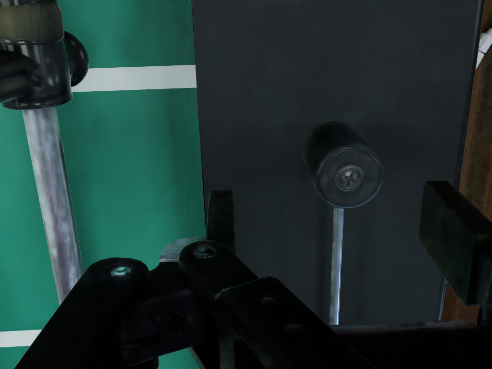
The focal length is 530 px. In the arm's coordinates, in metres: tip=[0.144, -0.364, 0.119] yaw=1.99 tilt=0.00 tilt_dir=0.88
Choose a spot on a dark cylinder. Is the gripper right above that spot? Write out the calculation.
Dark cylinder: pixel (349, 186)
Where the gripper would land: (298, 147)
Error right in the image ≈ 0.015 m
Error up in the image ≈ -0.005 m
Image right, in the arm's axes = (cos(yaw), sin(yaw)) = (cos(1.99), sin(1.99)) = (-0.407, 0.913)
Image up, in the arm's axes = (-sin(yaw), cos(yaw)) = (-0.913, -0.407)
Move = error right * image right + error up * image up = 0.015 * (-0.407, 0.913) + (-0.005) * (-0.913, -0.407) = (-0.002, 0.016) m
Goal = tip + move = (0.144, -0.364) + (-0.002, 0.016) = (0.142, -0.348) m
Distance to move = sqrt((-0.002)^2 + 0.016^2) = 0.016 m
Lined up (within 0.02 m)? 0.016 < 0.02, so yes
